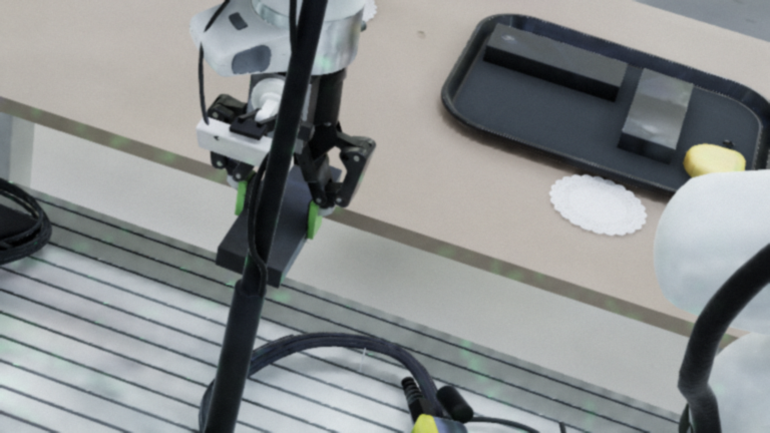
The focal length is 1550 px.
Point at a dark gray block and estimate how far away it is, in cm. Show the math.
Pixel: (640, 136)
Endpoints: (630, 108), (682, 124)
Apparent size = √((682 - 630)² + (124 - 108)²) = 54 px
Real size ≈ 5.7 cm
Depth = focal length × real size / apparent size = 1550 × 5.7 / 54 = 163.6 cm
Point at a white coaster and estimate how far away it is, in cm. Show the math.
Pixel: (600, 196)
Endpoints: (551, 191), (644, 219)
Apparent size = √((644 - 551)² + (219 - 191)²) = 97 px
Real size ≈ 9.5 cm
Depth = focal length × real size / apparent size = 1550 × 9.5 / 97 = 151.8 cm
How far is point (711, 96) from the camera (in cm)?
173.9
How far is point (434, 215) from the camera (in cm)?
145.8
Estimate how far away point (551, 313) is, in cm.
285.0
